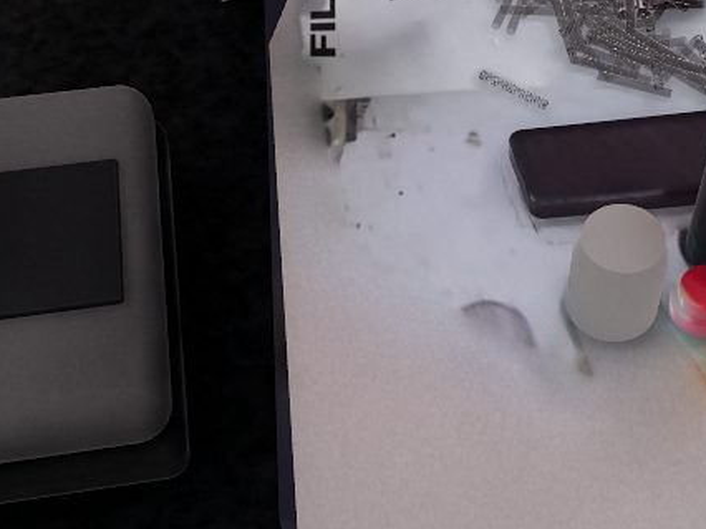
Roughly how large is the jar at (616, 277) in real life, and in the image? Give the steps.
Physical size ≈ 9.4 cm
Opposite edges: (608, 341), (627, 204)
Size in pixels = √((627 - 608)² + (341 - 204)²) = 138 px
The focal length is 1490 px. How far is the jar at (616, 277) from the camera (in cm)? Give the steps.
Depth = focal length · physical size / size in pixels = 1490 · 9.4 / 138 = 101.5 cm
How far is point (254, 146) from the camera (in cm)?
200.1
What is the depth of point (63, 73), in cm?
206.4
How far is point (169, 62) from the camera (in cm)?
208.4
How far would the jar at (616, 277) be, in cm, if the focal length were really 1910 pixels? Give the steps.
Depth = focal length · physical size / size in pixels = 1910 · 9.4 / 138 = 130.1 cm
